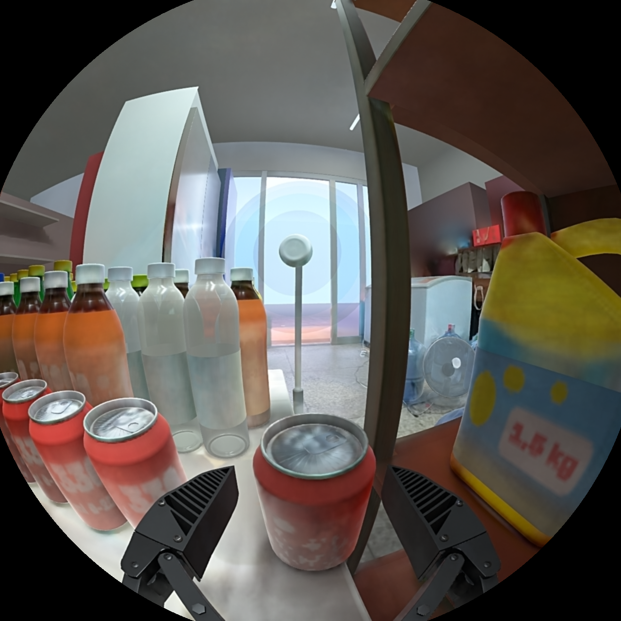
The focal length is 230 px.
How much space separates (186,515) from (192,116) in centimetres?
142.1

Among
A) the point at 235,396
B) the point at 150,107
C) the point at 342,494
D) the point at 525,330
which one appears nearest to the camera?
the point at 342,494

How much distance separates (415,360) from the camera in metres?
1.32

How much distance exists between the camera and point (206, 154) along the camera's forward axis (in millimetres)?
1161

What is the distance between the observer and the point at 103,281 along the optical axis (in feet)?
0.47

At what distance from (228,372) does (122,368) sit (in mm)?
104

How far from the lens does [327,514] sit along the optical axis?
7.3cm

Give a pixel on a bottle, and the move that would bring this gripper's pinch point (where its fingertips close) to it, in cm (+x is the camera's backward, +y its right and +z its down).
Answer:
[223,436], offset (-9.2, -9.2, 3.9)

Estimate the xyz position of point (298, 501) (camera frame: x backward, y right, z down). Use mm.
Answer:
(-72, -5, 80)

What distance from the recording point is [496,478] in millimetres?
92

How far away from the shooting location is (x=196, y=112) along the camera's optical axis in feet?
2.57

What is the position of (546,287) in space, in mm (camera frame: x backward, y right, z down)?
(-80, 134, -13)

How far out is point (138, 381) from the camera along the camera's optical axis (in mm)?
197

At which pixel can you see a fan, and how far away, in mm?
(444, 366), 1192 mm

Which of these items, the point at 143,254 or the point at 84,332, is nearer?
the point at 84,332

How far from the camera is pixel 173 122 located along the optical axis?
29.44 inches

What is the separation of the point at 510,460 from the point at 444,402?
4.717 ft

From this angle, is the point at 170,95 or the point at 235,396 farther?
the point at 170,95

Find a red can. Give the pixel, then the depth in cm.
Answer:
(324,452), 9.8 cm
